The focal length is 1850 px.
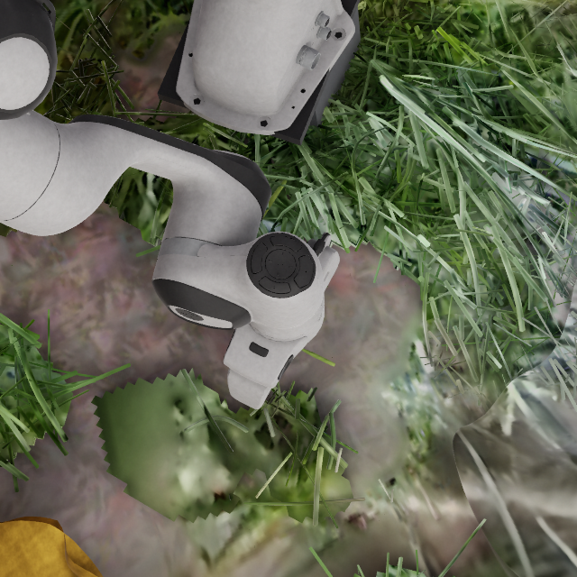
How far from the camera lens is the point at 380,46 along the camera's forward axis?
7.441ft

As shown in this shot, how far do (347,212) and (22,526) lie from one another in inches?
20.15

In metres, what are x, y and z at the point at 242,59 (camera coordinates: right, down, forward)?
(-0.050, -0.245, 1.987)

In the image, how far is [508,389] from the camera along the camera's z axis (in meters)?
2.095

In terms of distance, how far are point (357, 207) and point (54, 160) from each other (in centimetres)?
50.9

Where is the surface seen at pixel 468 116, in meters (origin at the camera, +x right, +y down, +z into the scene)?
(0.215, -0.206, 2.218)

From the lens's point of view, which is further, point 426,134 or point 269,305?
point 426,134

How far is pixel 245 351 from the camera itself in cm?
200.6

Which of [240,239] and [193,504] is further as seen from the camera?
[193,504]

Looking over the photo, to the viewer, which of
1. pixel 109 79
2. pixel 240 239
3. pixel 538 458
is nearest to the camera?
pixel 240 239

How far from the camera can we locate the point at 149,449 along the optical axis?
2.127m

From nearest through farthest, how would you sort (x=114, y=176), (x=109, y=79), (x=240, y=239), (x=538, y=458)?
1. (x=114, y=176)
2. (x=240, y=239)
3. (x=538, y=458)
4. (x=109, y=79)

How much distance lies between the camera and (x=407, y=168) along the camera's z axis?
2.177m

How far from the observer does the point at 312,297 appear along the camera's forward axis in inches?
74.88

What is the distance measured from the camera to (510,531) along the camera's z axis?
2046 millimetres

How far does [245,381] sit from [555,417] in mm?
354

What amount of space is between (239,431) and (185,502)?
0.102 meters

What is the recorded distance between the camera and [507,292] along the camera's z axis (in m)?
2.145

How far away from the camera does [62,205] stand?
5.789 ft

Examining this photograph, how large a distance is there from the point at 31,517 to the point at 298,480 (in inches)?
11.97

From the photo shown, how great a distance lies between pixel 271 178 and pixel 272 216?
0.050 m

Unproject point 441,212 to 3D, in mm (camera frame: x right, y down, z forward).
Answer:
(180, -90, 2185)

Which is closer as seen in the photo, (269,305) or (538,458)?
(269,305)
